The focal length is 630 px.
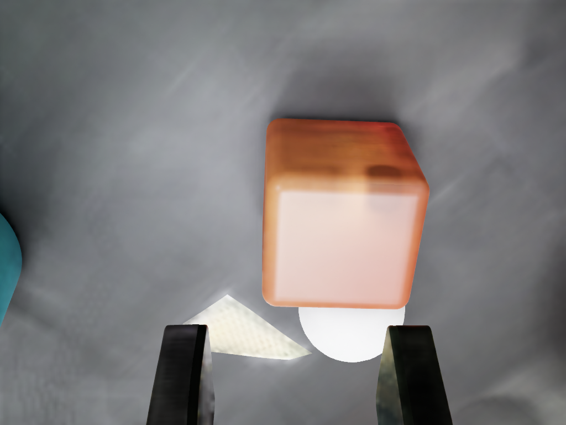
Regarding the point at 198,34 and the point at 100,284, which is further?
the point at 100,284

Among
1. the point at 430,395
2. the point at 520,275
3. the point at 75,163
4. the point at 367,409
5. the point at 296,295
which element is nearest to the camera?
the point at 430,395

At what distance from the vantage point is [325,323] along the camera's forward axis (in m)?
0.221

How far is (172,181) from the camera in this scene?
233 mm

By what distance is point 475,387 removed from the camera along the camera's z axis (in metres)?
0.287

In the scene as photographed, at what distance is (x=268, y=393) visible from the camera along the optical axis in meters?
0.288

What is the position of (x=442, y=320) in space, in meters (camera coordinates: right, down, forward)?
(0.068, 0.046, 0.267)

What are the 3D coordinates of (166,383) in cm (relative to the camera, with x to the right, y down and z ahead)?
(-1.7, 2.4, 9.0)

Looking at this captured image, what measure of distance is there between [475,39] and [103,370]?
205 millimetres

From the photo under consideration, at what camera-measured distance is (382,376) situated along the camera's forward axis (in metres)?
0.103

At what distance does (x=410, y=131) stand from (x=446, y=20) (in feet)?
0.129

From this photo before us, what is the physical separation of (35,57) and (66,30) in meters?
0.015

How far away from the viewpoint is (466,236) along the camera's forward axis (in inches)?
9.65

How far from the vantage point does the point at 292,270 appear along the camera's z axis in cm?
19.0

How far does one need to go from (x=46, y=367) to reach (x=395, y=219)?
0.181m

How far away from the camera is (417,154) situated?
227 mm

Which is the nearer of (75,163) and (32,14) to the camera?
(32,14)
